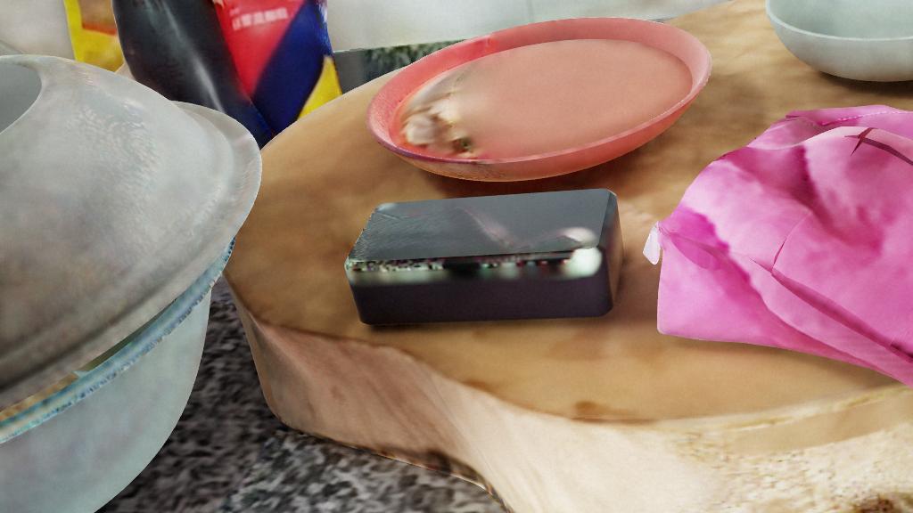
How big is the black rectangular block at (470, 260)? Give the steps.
True span ≈ 11.3 cm
Endpoints: (345, 269), (623, 251)
Span in the image = √((623 − 345)² + (269 − 251)²) = 279 px
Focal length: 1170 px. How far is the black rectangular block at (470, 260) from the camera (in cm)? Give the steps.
Depth = focal length × true span ÷ span in the image = 1170 × 11.3 ÷ 279 = 47.4 cm
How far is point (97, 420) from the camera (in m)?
0.472
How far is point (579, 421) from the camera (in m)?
0.415
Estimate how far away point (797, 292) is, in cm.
38.7
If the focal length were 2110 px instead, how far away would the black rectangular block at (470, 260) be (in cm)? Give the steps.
Depth = focal length × true span ÷ span in the image = 2110 × 11.3 ÷ 279 = 85.5 cm
